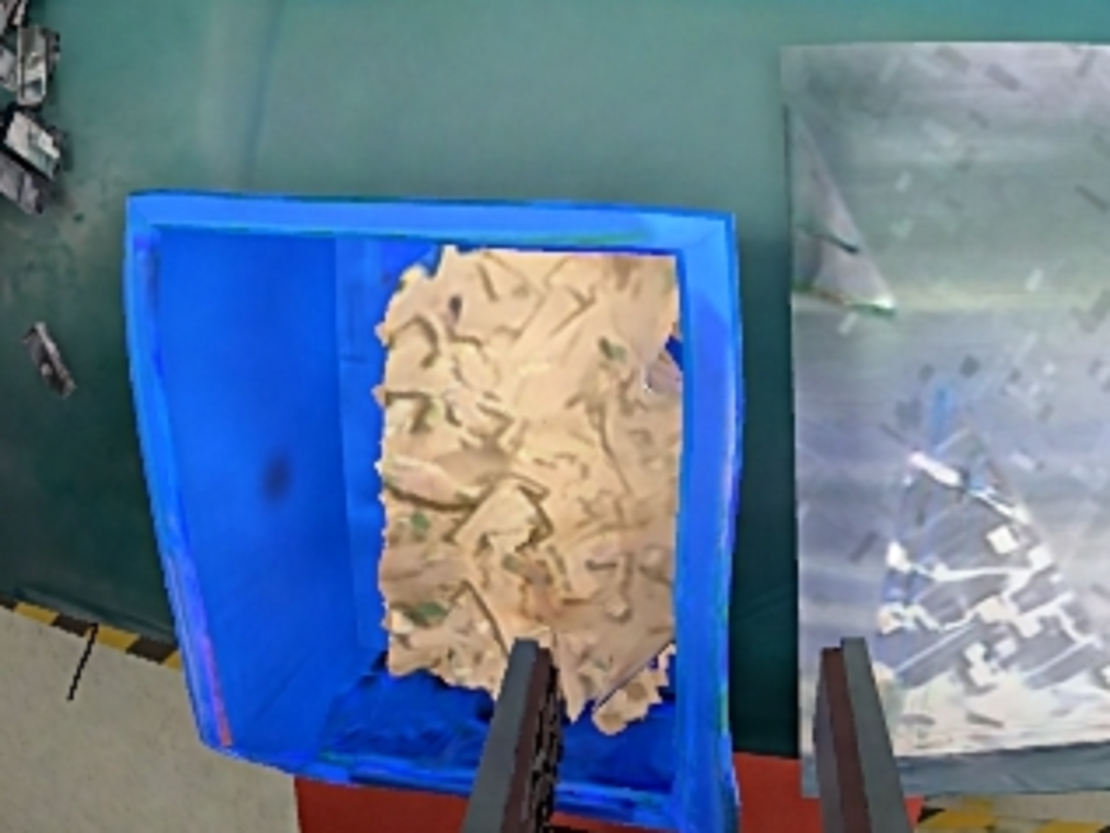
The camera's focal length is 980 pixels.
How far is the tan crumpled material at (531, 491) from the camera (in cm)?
21.8
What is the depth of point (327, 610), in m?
0.219
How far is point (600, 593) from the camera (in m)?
0.215
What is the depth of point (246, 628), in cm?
18.2
